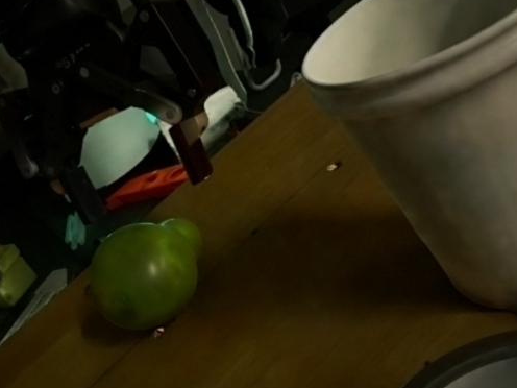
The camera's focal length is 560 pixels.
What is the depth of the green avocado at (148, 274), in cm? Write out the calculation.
True size ≈ 6.3 cm
Edges: (89, 274), (197, 274)
Size in pixels = 197 - 89 = 108 px
Distance = focal length · true size / size in pixels = 560 · 6.3 / 108 = 32.7 cm
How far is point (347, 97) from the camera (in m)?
0.175
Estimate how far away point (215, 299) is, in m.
0.335
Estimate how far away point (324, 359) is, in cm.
25.3
